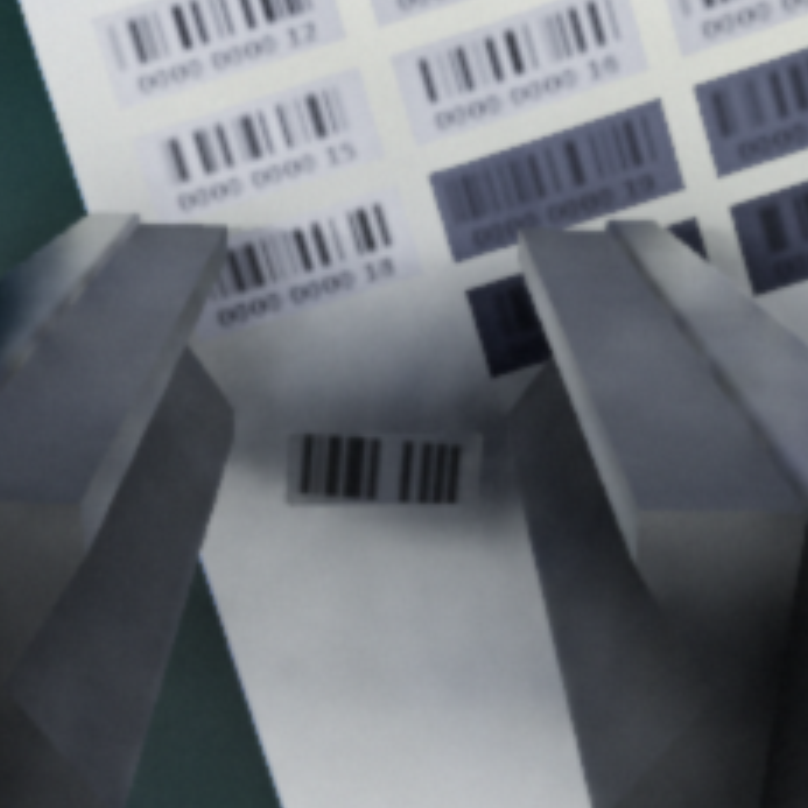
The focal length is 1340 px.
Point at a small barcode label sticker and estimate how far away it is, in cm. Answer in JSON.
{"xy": [323, 473], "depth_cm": 12.4}
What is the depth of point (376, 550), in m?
0.128
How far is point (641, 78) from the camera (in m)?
0.122
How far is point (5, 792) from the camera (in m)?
0.067
